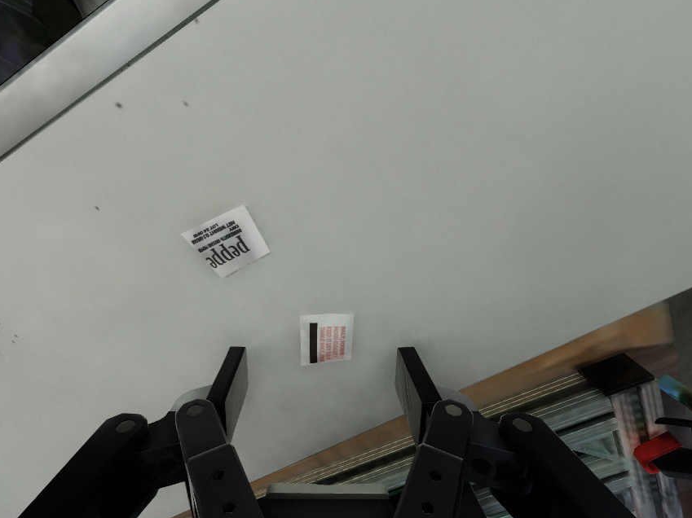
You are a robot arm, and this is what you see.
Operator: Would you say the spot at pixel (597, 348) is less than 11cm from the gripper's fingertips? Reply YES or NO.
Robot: NO
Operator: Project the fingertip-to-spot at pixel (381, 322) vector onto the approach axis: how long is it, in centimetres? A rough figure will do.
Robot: 1cm
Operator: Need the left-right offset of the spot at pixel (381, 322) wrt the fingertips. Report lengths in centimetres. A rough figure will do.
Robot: right: 3cm
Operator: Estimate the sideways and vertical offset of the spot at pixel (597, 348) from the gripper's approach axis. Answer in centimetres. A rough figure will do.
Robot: right: 24cm and down: 7cm
